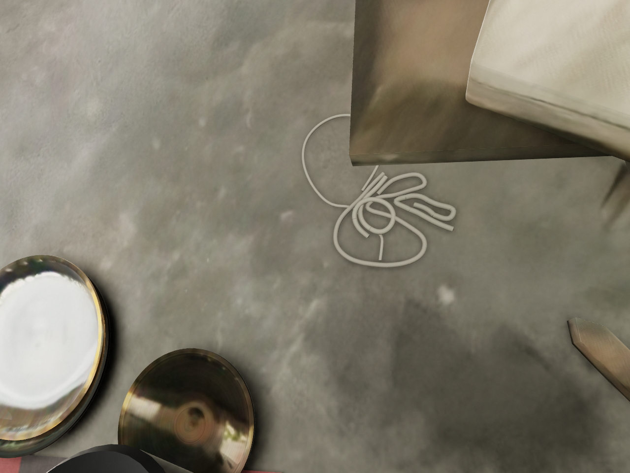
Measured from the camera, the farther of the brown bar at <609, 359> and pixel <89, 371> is pixel <89, 371>.
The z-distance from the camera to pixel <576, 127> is 0.36 meters.
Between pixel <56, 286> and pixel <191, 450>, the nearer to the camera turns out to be pixel <191, 450>.
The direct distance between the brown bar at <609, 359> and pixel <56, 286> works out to 0.88 meters.
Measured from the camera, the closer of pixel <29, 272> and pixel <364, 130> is pixel <364, 130>.
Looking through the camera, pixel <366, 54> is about 0.46 meters away.
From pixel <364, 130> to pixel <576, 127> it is 0.18 meters.
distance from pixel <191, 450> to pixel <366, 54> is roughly 0.59 meters
